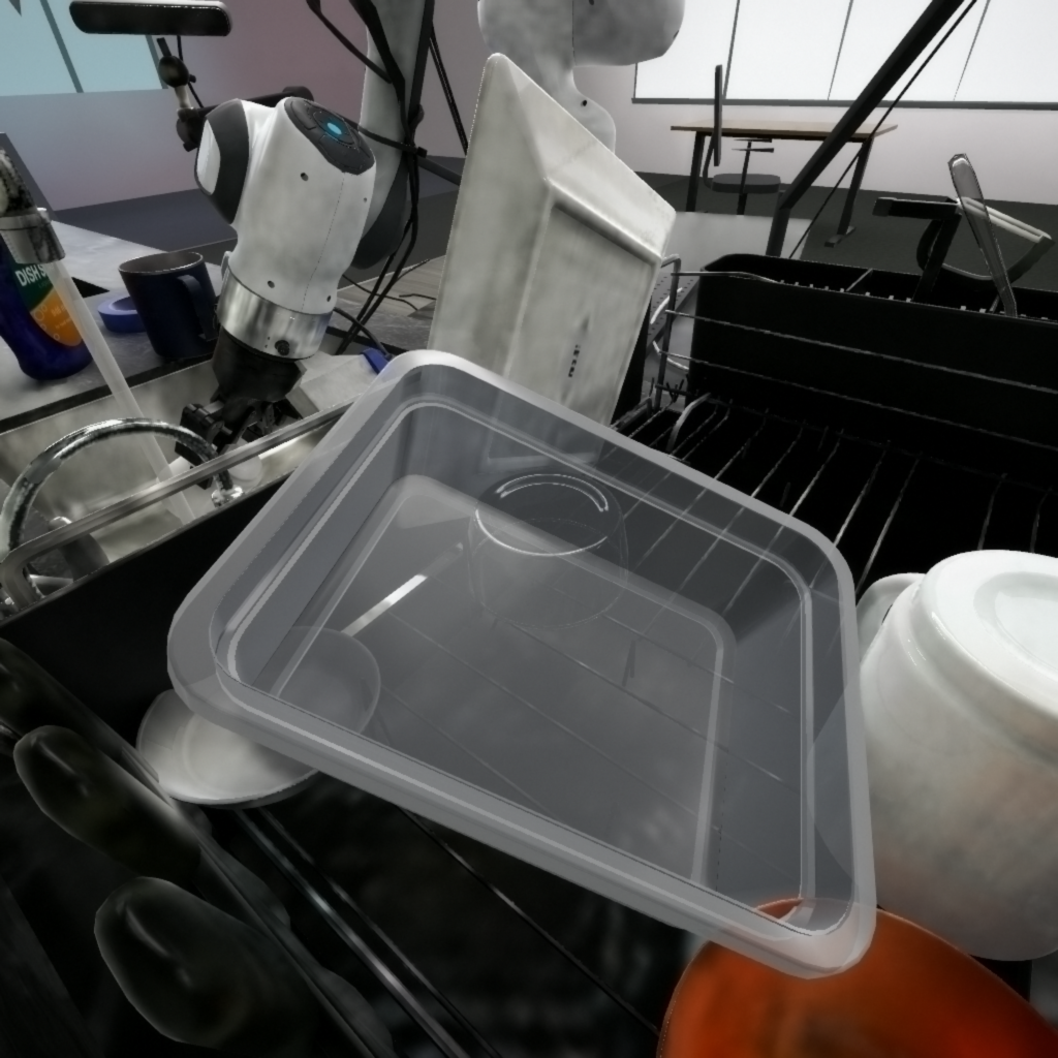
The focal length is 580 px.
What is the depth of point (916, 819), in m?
0.155
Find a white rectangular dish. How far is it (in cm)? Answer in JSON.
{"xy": [561, 297], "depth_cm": 26.5}
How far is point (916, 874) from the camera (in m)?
0.160
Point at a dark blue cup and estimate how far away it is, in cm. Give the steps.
Position in the image: (179, 302)
Edges: (157, 253), (191, 357)
Apparent span = √((191 − 157)² + (357 − 253)²) = 109 px
Physical span ≈ 13.2 cm
Depth = focal length × physical span ÷ apparent span = 580 × 13.2 ÷ 109 = 70.2 cm
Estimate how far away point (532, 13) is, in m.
0.696
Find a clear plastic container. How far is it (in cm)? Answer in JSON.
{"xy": [491, 661], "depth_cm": 20.4}
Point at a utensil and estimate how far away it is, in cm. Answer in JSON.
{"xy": [981, 231], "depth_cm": 31.8}
